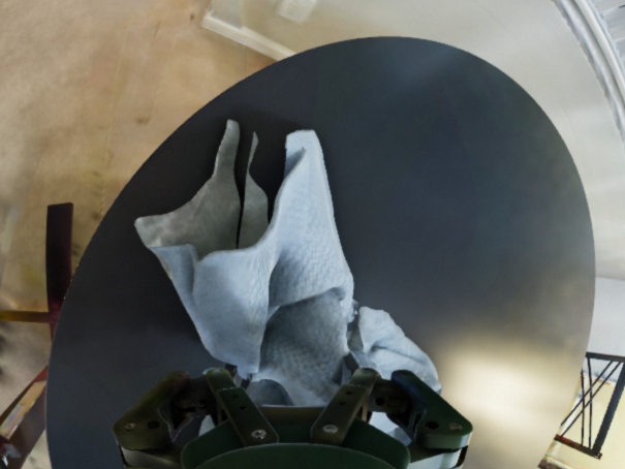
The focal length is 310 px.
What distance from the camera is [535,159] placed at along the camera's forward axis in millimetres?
373

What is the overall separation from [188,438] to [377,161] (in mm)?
270

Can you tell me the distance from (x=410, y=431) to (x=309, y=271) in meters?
0.101

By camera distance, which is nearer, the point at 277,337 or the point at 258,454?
the point at 258,454

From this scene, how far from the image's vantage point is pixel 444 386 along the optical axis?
0.966 feet

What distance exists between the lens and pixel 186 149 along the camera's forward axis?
7.40 inches

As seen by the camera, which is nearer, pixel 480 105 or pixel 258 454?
pixel 258 454

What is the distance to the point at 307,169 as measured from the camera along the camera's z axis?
0.536 feet

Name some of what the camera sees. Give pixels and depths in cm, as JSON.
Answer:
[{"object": "light blue cloth", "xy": [277, 295], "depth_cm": 16.4}]

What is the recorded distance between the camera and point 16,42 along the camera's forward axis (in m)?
0.571

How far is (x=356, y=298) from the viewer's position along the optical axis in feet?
0.794

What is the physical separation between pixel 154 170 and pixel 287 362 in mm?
145

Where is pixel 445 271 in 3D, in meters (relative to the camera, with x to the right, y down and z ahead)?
(0.132, 0.035, 0.284)

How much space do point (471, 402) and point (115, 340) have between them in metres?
0.400

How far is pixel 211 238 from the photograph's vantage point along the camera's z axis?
6.16 inches

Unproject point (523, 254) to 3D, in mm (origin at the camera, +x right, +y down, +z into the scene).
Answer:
(288, 24, 353)

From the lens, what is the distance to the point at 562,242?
16.58 inches

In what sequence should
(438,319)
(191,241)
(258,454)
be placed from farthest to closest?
(438,319), (191,241), (258,454)
